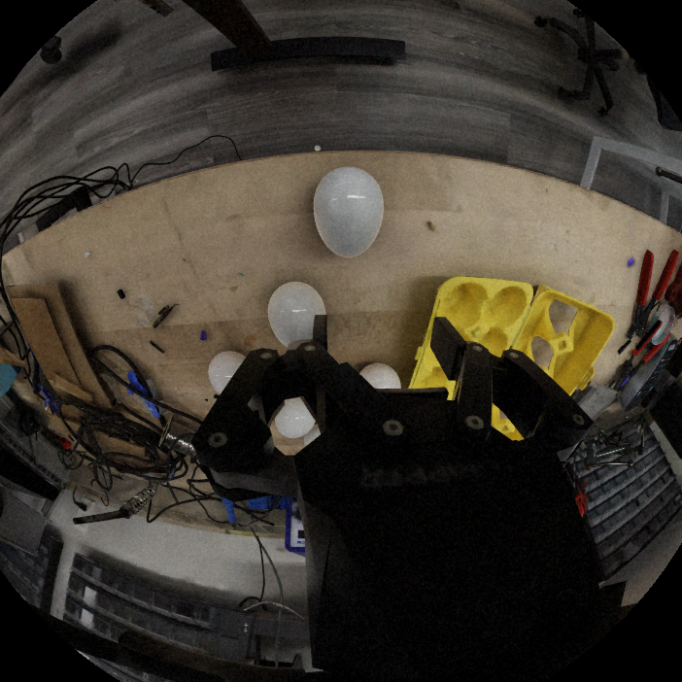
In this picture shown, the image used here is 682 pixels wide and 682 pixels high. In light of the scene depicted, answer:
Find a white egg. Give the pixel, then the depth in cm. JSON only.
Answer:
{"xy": [356, 230], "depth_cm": 15.8}

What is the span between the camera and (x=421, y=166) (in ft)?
0.555

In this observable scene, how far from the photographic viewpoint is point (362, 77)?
0.696 meters

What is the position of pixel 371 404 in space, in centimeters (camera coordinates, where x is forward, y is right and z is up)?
(8.2, 0.9, -1.9)

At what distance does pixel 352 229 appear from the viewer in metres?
0.157

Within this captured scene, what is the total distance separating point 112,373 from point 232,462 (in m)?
0.308

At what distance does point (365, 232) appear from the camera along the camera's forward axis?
0.161 meters

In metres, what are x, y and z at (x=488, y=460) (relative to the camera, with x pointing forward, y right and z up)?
(0.071, 0.044, -0.036)

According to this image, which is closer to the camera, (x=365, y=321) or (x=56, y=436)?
(x=365, y=321)

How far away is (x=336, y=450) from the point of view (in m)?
0.075

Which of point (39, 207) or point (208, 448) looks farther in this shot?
point (39, 207)

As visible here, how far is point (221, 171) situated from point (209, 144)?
1.007m

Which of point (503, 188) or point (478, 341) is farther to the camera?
point (478, 341)

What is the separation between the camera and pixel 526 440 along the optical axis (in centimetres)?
8.2

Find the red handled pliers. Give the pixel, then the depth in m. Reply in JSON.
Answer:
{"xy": [643, 282], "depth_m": 0.223}

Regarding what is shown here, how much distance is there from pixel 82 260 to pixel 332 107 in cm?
99.7

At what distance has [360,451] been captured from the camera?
0.075 metres

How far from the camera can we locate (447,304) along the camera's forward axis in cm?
24.0

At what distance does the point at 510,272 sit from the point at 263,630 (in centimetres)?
69.1
